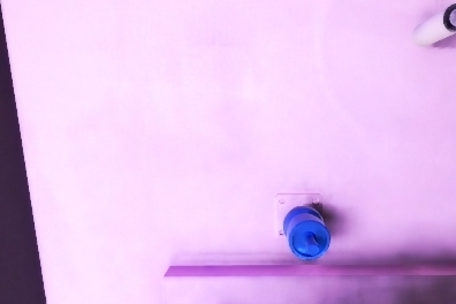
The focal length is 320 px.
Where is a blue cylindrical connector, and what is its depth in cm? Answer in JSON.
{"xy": [309, 237], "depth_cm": 9.3}
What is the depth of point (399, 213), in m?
0.12
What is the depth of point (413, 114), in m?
0.11
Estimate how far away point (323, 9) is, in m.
0.11
